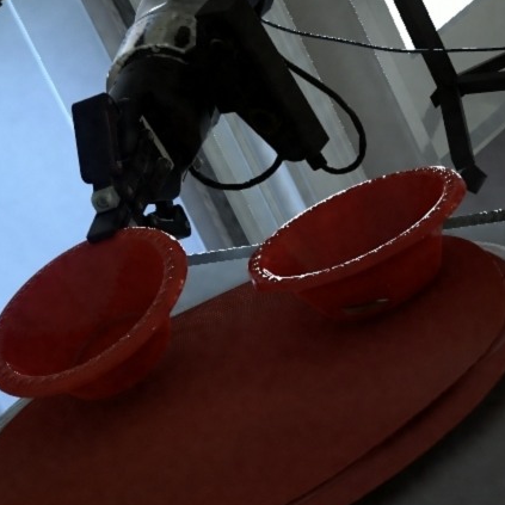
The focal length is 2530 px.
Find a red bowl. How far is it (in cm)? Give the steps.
Location: (386, 234)
Edges: (282, 291), (461, 201)
Span in pixels = sqrt((461 - 282)**2 + (291 - 201)**2) = 200 px
Actual span ~ 12.2 cm
Depth = focal length * actual span / span in pixels = 2530 * 12.2 / 200 = 154.3 cm
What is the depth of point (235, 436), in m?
1.502
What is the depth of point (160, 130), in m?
1.779
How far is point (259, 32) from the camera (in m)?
1.765
